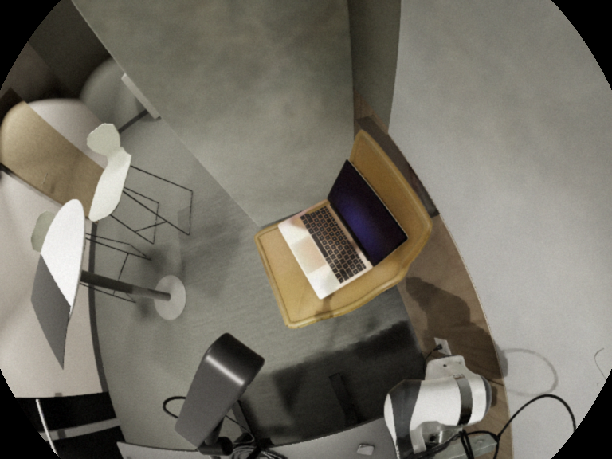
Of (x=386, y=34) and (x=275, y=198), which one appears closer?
(x=386, y=34)

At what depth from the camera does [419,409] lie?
232 mm

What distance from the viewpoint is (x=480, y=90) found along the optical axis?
0.914ft

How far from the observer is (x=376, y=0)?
14.76 inches

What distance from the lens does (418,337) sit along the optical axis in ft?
3.977

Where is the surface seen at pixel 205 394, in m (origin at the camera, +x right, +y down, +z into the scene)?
(-0.068, 0.111, 0.118)

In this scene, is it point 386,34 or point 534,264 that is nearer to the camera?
point 534,264

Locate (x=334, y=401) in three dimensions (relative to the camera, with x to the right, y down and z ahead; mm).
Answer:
(181, 1100, 1194)

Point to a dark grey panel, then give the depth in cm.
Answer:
[51, 292], 61.1 cm

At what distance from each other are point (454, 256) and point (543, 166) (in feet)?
1.435

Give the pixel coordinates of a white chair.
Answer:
(111, 197)

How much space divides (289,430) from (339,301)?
4.015 feet

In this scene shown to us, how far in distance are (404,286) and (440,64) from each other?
115.8 cm

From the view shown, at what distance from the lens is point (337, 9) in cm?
50.5

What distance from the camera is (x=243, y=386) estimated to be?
109 millimetres

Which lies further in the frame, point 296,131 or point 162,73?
point 296,131

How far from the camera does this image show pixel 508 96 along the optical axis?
22.7 centimetres

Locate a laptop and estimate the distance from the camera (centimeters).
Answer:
(361, 228), 74.3 centimeters

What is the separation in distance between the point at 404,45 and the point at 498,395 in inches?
41.58

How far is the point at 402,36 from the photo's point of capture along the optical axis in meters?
0.389
